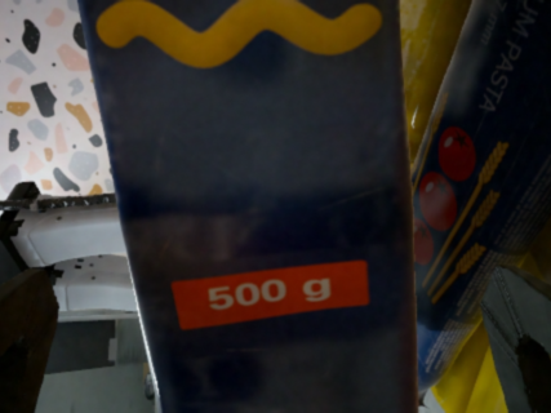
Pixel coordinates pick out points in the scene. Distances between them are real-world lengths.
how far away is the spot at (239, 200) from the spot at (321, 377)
Approximately 0.052 meters

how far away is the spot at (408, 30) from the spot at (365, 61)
Approximately 0.154 meters

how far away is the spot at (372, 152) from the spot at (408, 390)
Approximately 0.065 meters

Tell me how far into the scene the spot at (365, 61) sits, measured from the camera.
Approximately 0.095 meters

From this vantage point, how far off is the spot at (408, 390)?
Approximately 0.117 meters

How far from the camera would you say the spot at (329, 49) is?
Approximately 0.095 meters

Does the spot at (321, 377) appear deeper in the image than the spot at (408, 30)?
No

